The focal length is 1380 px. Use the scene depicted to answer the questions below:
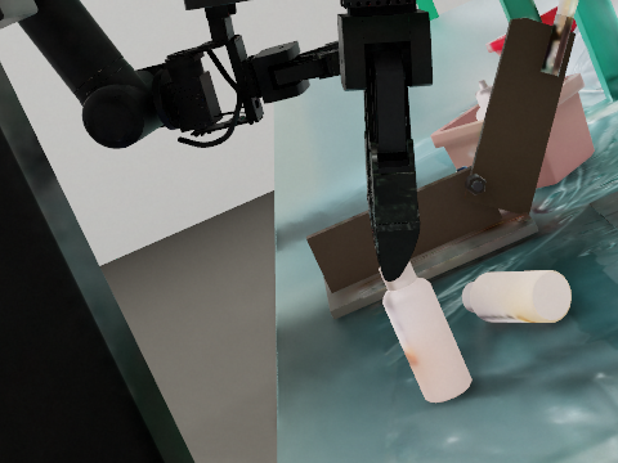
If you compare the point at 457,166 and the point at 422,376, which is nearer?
the point at 422,376

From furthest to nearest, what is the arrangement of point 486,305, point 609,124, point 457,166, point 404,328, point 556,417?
point 609,124, point 457,166, point 486,305, point 404,328, point 556,417

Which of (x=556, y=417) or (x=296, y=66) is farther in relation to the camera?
(x=296, y=66)

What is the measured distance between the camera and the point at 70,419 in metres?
1.242

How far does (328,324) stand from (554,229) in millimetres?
215

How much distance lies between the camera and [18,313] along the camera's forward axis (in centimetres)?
122.2

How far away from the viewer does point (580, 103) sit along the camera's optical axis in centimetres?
139.5

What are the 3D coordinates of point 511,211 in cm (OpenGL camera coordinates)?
(18.7, 1.8, -126.9)

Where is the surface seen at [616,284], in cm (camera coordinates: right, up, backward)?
(22.2, -3.9, -99.5)

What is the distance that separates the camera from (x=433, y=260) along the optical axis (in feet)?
4.080

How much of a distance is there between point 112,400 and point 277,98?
482mm

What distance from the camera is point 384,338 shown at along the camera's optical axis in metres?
1.113

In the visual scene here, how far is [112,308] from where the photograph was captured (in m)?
1.332

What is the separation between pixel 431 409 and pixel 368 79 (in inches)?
8.75

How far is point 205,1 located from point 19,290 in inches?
17.87

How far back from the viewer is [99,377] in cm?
123.6

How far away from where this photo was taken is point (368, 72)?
877mm
